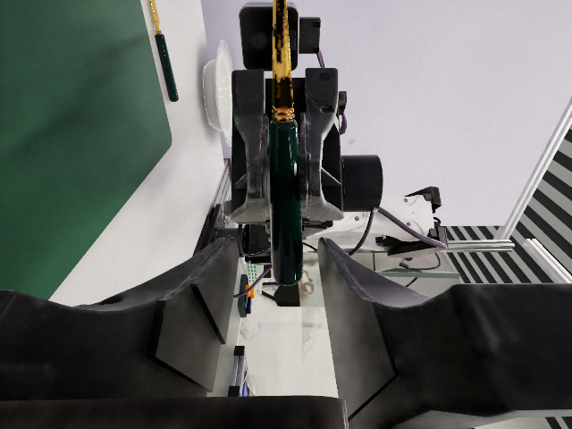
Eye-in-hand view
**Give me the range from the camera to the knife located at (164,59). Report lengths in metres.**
0.399 metres

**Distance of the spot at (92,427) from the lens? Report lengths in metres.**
0.026 metres

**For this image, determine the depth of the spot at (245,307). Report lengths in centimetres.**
100.9 centimetres

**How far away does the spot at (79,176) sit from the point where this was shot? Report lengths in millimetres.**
244 millimetres

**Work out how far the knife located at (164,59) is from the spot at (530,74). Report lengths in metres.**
0.839 metres

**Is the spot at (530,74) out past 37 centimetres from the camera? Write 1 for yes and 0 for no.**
1

